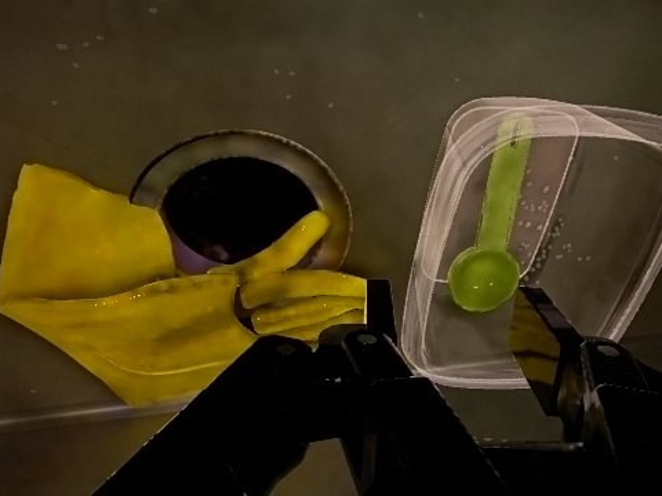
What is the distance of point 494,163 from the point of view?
285 mm

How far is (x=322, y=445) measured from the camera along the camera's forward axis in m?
0.329

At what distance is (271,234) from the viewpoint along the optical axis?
1.189ft

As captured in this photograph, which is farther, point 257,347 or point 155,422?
point 155,422

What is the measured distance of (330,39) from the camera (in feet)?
0.819

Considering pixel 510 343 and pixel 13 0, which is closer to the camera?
pixel 510 343

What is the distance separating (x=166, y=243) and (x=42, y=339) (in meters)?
0.101

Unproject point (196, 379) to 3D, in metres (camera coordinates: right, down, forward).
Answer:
(-0.085, 0.084, 0.347)

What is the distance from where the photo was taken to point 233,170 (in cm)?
33.8

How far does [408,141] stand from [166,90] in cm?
12.3

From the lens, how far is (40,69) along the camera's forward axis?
0.796 ft

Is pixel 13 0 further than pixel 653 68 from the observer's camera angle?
No

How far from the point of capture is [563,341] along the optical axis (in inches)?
5.14

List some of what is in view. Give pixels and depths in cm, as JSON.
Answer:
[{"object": "yellow glove", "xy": [124, 331], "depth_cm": 30.5}, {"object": "green measuring spoon", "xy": [498, 280], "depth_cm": 33.0}]

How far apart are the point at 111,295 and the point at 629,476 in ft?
0.935

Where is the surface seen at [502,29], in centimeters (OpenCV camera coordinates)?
(8.1, -10.3, 25.6)

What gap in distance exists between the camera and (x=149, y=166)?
276 mm

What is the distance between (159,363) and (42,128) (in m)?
0.141
